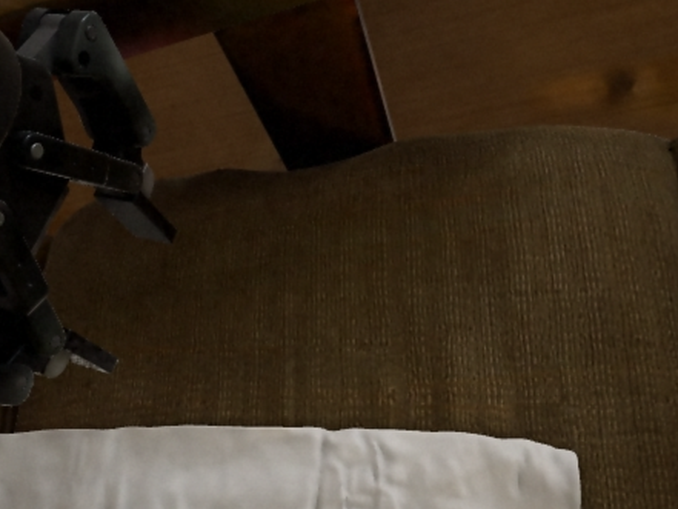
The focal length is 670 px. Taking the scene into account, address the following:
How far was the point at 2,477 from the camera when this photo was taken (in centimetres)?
51.7

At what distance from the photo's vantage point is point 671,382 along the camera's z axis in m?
0.439

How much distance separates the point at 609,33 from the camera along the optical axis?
115.4 cm

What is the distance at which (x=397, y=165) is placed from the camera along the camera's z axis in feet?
1.752

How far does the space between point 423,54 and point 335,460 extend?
955 mm

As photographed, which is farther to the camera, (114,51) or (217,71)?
(217,71)

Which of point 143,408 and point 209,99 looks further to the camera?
point 209,99

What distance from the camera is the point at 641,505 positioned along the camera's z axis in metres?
0.409

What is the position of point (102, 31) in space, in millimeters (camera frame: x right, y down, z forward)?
(-85, -80, 238)

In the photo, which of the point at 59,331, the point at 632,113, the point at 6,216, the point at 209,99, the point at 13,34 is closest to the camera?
the point at 6,216

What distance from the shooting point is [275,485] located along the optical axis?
441 mm

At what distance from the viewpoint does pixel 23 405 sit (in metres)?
0.551

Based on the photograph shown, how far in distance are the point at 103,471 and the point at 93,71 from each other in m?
0.345

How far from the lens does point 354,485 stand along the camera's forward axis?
42.8 cm

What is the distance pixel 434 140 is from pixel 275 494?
0.303 m

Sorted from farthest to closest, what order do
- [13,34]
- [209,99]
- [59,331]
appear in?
[209,99], [13,34], [59,331]

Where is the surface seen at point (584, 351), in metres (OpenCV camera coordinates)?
(0.163, 0.064, 0.446)

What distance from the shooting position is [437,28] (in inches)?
49.44

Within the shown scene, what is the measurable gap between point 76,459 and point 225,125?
87.8 cm

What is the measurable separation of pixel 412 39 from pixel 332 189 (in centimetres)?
81.8

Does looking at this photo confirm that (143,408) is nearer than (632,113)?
Yes

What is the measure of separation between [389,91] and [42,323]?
1.049 m

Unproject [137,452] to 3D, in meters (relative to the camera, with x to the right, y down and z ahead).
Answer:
(-0.148, 0.145, 0.484)
